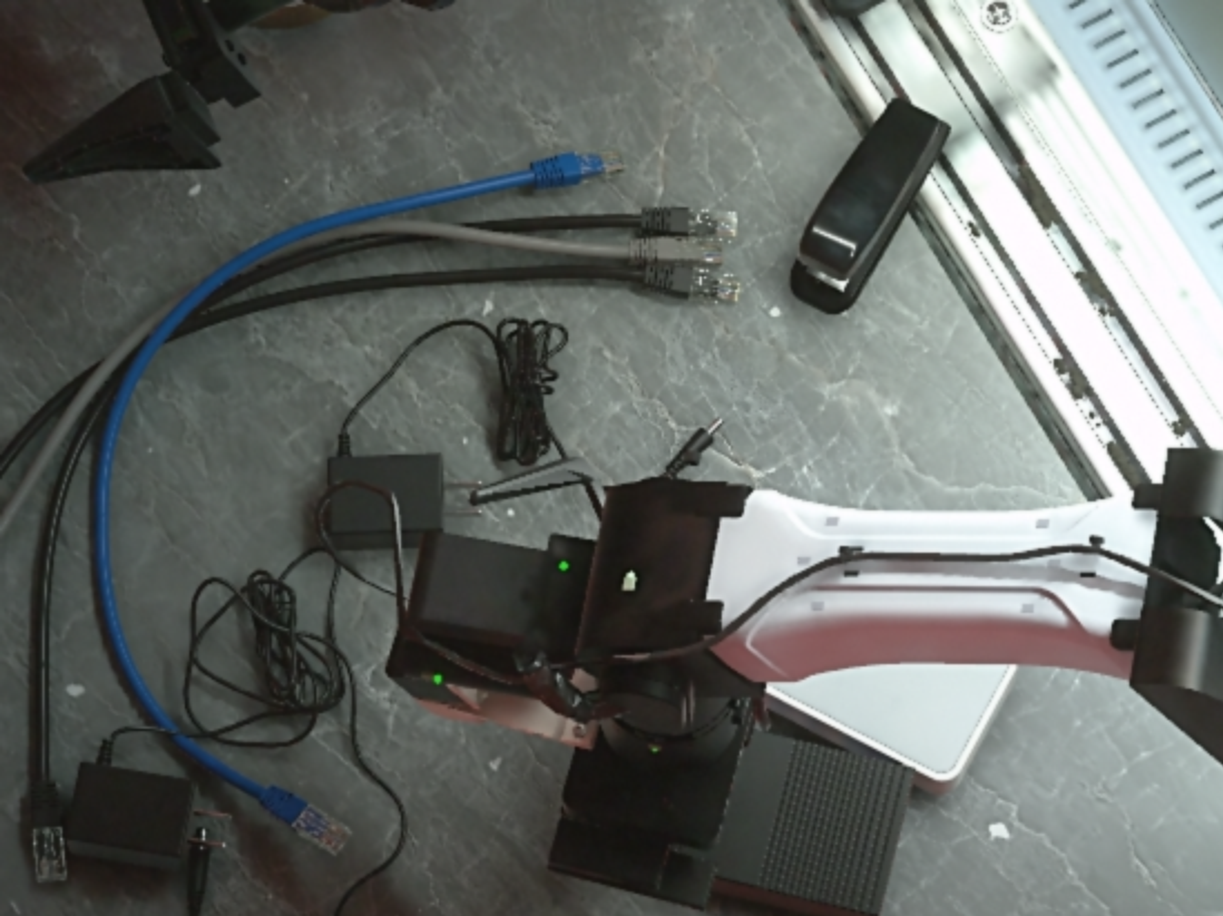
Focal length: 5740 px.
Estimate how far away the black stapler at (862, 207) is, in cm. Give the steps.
Physical size ≈ 10.0 cm
Edges: (807, 305), (919, 109)
Size in the image = √((919 - 807)² + (305 - 109)²) = 226 px
Depth = focal length · physical size / size in the image = 5740 · 10.0 / 226 = 254.0 cm
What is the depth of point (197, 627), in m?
2.47
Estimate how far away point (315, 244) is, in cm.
250.7
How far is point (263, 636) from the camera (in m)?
2.46
